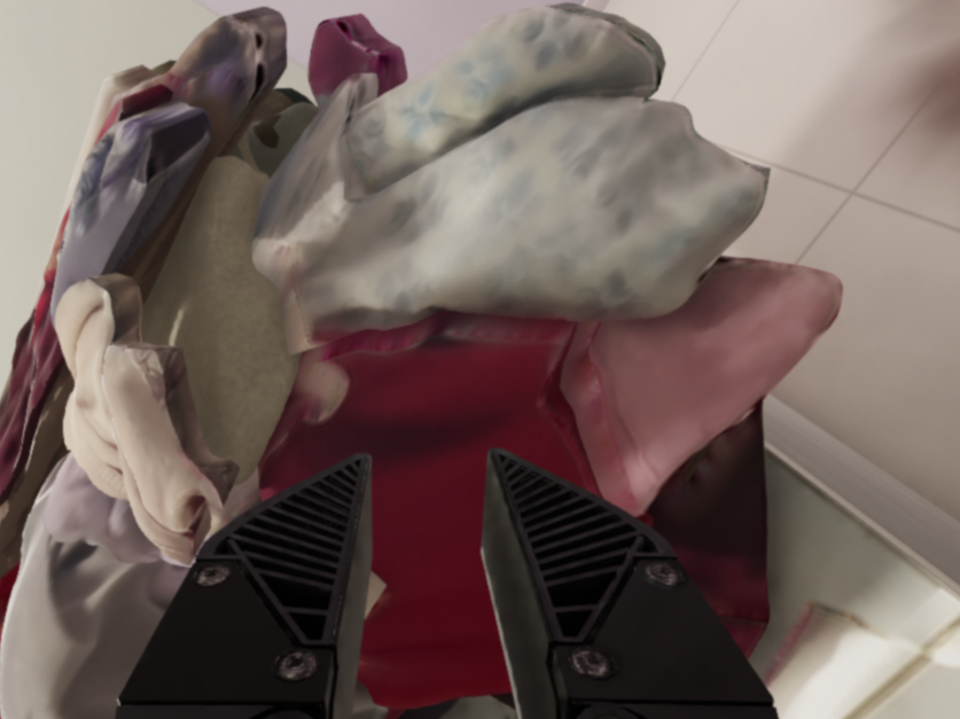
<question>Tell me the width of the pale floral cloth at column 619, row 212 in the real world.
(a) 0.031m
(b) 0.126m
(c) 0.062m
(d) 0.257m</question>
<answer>(b)</answer>
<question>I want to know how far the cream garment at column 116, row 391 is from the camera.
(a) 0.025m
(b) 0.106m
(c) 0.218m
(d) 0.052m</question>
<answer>(c)</answer>
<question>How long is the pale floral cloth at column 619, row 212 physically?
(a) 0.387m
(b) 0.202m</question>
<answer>(b)</answer>
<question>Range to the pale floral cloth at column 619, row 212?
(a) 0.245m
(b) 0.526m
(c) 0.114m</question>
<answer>(a)</answer>
